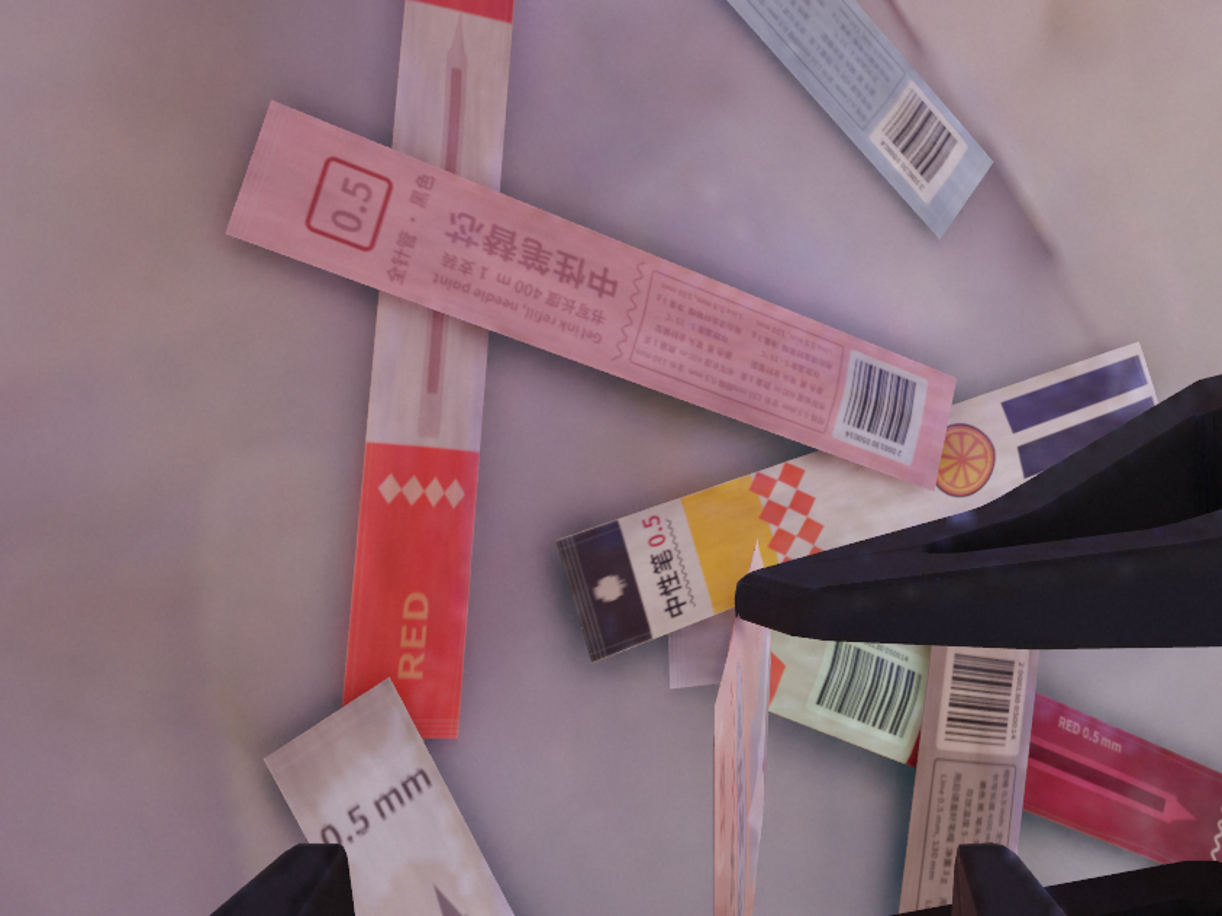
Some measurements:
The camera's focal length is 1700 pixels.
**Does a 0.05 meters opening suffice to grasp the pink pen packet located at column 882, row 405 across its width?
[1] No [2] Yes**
[2] Yes

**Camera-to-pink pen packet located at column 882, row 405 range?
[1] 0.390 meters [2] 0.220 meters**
[1] 0.390 meters

